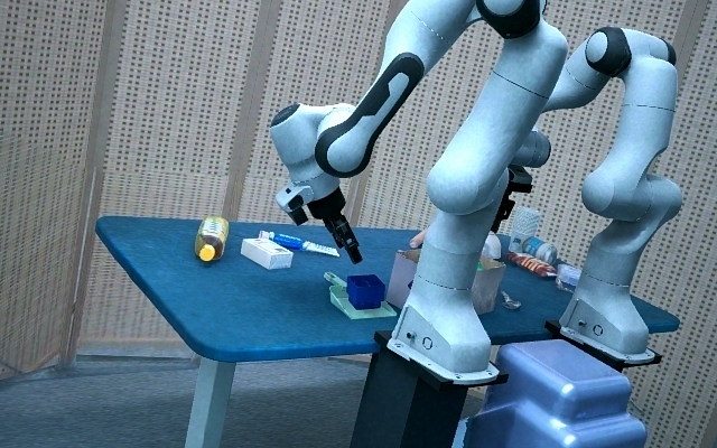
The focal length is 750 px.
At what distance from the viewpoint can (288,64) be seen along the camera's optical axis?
2.617 metres

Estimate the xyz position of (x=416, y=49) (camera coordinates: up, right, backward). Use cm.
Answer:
(30.2, 10.0, -130.7)

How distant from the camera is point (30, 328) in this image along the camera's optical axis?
2371mm

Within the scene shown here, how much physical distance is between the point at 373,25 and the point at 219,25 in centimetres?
57.9

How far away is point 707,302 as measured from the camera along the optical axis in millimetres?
2472

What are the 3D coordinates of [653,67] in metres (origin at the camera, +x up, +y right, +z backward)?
(0.334, 0.631, -1.611)

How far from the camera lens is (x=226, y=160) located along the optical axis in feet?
8.608

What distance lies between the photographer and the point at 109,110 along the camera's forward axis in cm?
237.3

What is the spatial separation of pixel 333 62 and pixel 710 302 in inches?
59.68

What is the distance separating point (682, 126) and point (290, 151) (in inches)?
64.45

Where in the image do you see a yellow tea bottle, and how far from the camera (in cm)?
(214,231), 169.4 cm

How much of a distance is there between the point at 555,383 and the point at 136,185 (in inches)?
63.34

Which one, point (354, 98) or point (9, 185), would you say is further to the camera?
point (354, 98)

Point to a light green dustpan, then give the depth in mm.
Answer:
(338, 297), 1636 mm

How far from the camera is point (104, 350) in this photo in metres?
2.632

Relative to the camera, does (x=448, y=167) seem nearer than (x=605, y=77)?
Yes

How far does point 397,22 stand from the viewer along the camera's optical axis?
1335 mm

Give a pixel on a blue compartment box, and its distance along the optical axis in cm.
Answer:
(366, 291), 158.2 cm

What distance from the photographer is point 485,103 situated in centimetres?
130.4

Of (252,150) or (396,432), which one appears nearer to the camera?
(396,432)
